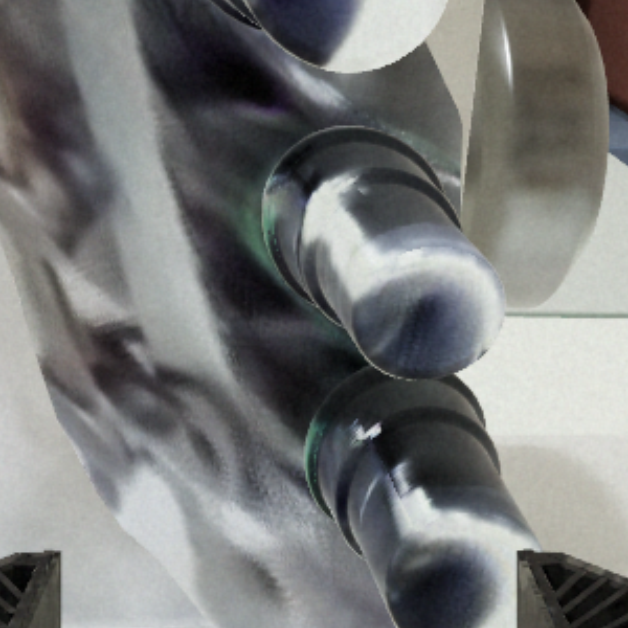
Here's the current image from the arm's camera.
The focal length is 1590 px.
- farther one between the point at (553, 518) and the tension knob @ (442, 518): the point at (553, 518)
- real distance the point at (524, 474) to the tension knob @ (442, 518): 34.9 centimeters
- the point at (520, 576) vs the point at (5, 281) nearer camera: the point at (520, 576)
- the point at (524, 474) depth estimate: 53.8 centimeters
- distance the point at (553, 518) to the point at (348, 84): 31.5 centimeters
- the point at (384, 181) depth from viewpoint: 20.3 centimeters
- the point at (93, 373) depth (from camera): 22.9 centimeters
